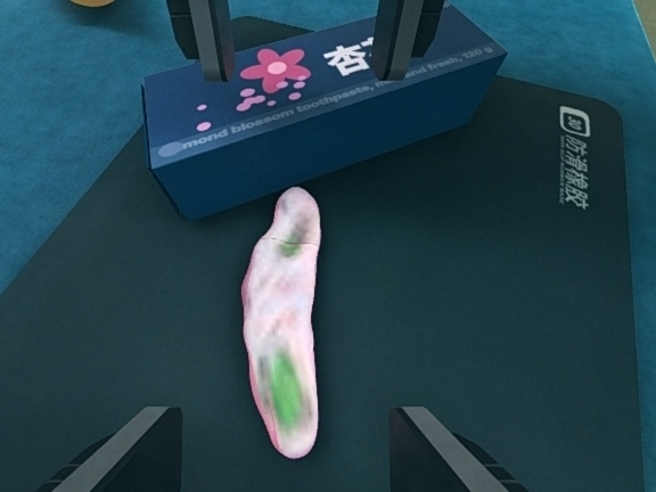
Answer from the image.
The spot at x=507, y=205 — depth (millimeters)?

163 millimeters

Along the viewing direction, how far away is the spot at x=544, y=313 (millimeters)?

141 millimeters

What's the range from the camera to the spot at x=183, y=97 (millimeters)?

123 millimeters

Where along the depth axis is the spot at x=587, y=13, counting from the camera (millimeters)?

249 millimeters

